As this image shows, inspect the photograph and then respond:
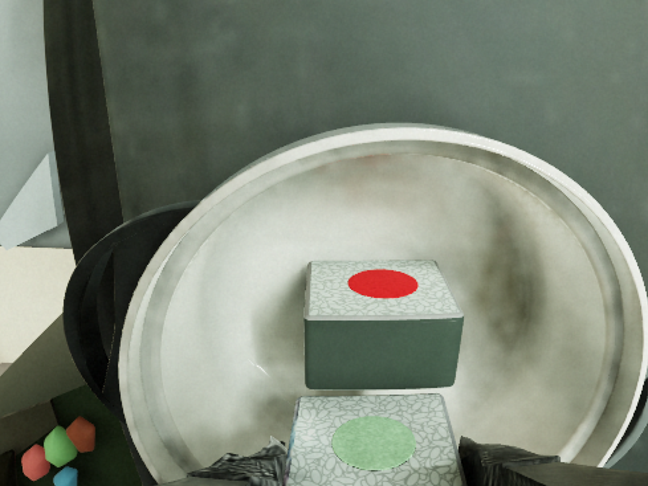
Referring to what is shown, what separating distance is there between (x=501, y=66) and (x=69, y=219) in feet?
0.460

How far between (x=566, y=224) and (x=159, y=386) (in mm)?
94

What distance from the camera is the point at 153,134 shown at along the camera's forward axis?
0.437 ft

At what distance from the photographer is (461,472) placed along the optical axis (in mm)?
89

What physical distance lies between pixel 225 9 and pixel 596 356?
0.133m

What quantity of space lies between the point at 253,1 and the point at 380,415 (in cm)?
11.3

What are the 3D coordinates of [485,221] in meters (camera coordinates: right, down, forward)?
(0.047, -0.006, 0.137)

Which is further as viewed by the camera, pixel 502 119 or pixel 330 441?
pixel 502 119

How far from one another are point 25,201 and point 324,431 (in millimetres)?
363

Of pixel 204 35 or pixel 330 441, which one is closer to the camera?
pixel 330 441

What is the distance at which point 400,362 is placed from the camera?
0.365ft

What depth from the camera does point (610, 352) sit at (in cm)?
9.9

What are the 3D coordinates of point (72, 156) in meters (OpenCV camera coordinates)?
(-0.078, -0.027, 0.136)

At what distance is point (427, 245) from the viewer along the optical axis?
14.1 centimetres

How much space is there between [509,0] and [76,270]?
132mm

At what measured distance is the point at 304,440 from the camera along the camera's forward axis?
0.101m

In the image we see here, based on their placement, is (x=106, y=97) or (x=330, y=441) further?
(x=106, y=97)

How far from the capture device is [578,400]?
11.0cm

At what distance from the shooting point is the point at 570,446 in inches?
4.25

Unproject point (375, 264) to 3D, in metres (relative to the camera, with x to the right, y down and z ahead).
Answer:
(0.015, 0.006, 0.138)

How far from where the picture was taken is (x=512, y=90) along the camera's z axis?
0.129 m
